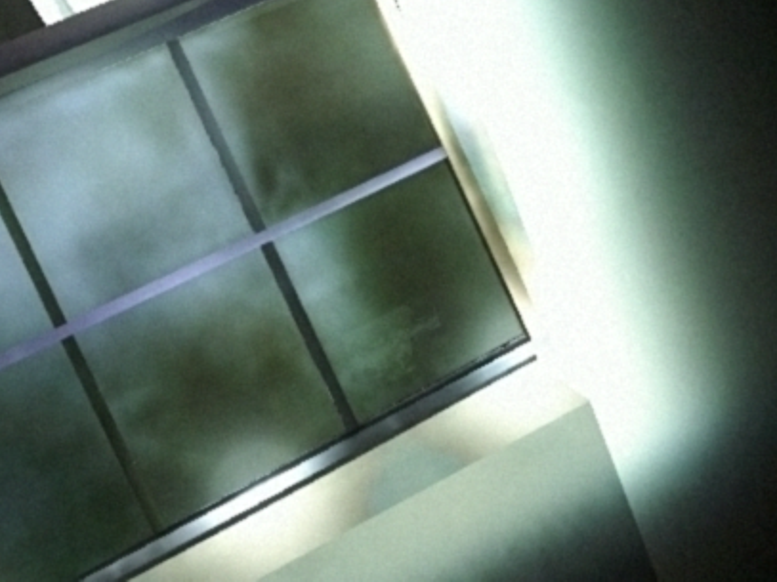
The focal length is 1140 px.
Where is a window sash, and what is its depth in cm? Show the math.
Location: (237, 182)
Edge pixels: (34, 64), (241, 512)
Span in the image = √((241 − 34)² + (512 − 64)²) = 494 px
Real span ≈ 84.7 cm
Distance from the camera = focal length × real span ÷ span in the image = 1140 × 84.7 ÷ 494 = 195.5 cm
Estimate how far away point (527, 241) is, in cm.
216.6
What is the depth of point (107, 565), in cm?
191.5
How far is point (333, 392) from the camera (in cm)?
202.8
